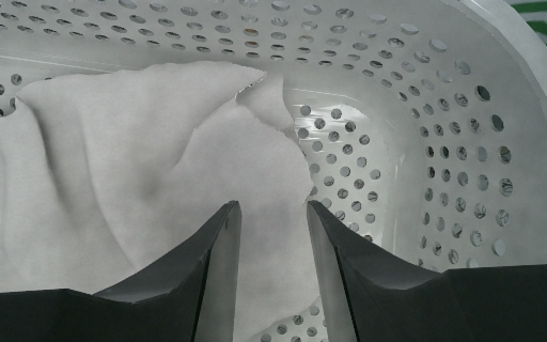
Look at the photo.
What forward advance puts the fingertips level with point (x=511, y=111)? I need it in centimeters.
1.4 cm
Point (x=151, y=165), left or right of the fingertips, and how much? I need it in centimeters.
6.5 cm left
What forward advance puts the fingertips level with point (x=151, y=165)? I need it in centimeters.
4.4 cm
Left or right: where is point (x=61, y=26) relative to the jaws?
Left
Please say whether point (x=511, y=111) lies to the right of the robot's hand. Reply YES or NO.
YES
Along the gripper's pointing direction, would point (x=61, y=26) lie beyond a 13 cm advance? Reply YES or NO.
NO
